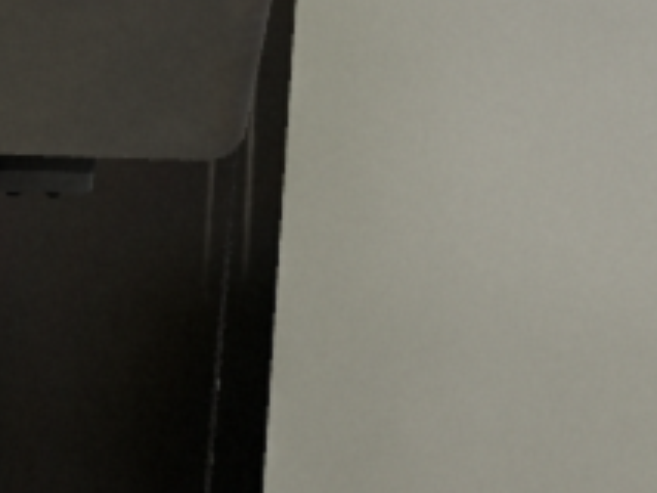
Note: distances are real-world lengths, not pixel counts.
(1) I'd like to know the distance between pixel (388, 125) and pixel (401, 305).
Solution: 0.18 metres
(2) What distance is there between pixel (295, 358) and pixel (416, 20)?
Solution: 0.38 metres
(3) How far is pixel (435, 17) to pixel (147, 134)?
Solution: 1.49 metres
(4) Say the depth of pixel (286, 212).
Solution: 1.84 metres
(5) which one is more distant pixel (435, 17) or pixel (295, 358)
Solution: pixel (435, 17)
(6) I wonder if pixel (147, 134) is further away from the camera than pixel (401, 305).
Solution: no
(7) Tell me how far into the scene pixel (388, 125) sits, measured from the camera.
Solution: 1.93 metres
